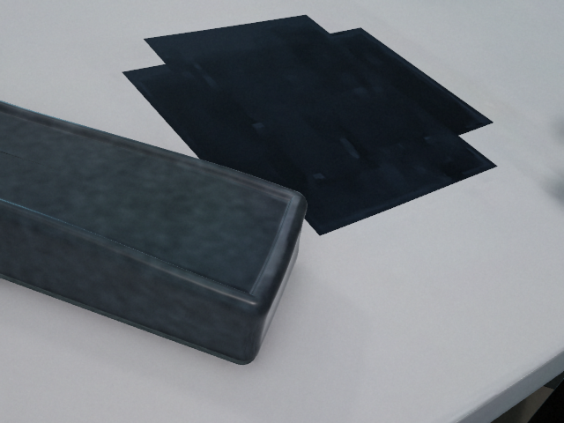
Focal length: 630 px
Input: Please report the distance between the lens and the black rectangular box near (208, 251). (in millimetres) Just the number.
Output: 172
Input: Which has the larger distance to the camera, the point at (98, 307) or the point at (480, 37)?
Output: point at (480, 37)
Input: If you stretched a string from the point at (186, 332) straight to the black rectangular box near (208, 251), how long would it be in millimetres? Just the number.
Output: 23
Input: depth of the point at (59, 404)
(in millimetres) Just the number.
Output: 159
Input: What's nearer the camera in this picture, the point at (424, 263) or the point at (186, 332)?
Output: point at (186, 332)
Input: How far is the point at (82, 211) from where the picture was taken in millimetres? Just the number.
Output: 175
